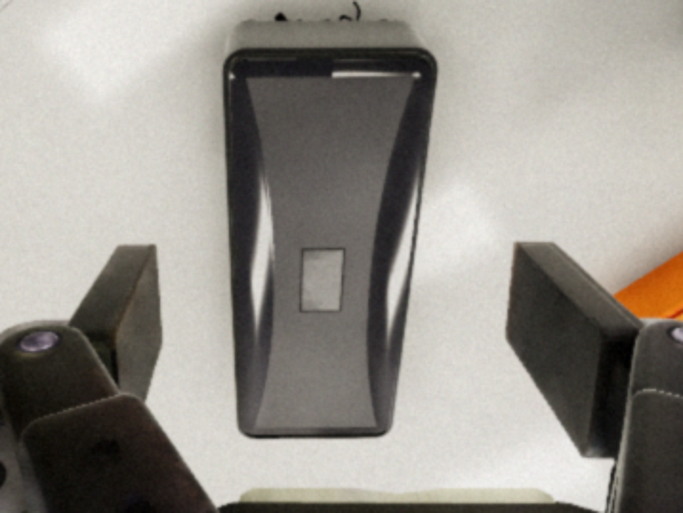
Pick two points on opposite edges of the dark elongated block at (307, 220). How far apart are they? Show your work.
True size ≈ 4.7 cm
Edges: (227, 220), (419, 220)
Size in pixels = 419 - 227 = 192 px
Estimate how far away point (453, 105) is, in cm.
17.9
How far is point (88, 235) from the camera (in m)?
0.199
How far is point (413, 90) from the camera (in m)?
0.148
